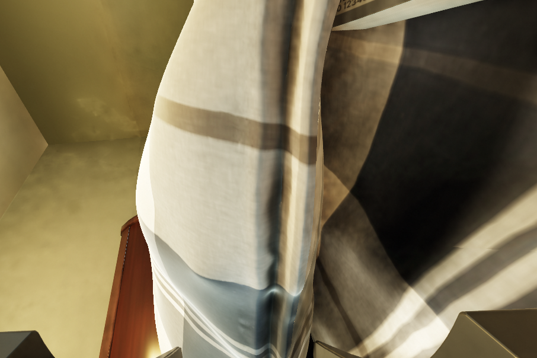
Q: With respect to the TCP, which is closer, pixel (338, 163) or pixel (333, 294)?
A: Nearer: pixel (333, 294)
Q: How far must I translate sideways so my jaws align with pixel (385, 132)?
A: Estimate: 0.066 meters to the right.
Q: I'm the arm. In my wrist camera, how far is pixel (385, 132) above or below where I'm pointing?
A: You need 0.122 meters up.
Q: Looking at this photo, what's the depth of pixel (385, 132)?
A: I'd estimate 0.116 meters.
